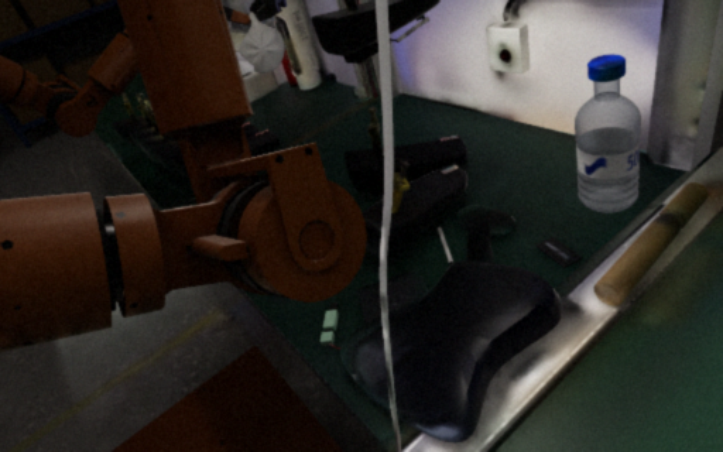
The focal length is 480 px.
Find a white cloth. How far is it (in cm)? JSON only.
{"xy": [256, 44], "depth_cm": 85.9}
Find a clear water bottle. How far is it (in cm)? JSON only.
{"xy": [617, 170], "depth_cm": 55.4}
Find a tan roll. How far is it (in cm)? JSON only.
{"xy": [610, 295], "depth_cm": 46.7}
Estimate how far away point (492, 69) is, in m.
0.80
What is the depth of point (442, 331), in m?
0.48
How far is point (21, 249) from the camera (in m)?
0.23
